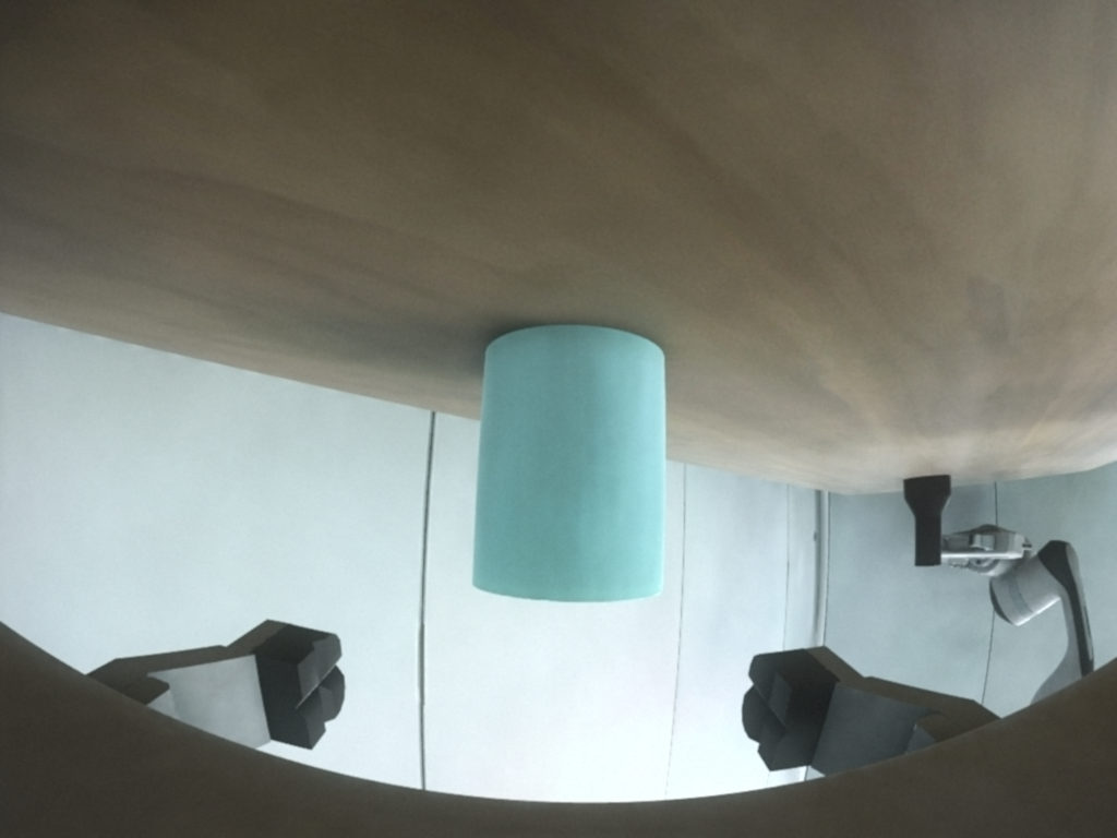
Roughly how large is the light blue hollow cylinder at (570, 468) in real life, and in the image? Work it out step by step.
True span ≈ 7.9 cm
Endpoints: (566, 602), (576, 325)
Apparent span = √((576 - 566)² + (602 - 325)²) = 277 px
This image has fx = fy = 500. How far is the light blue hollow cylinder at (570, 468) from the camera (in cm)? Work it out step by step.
Depth = focal length · true span / apparent span = 500 · 7.9 / 277 = 14.3 cm
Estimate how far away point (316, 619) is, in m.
0.26
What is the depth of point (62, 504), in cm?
15.0
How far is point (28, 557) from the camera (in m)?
0.13
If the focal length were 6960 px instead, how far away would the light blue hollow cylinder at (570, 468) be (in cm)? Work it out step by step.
Depth = focal length · true span / apparent span = 6960 · 7.9 / 277 = 198.5 cm
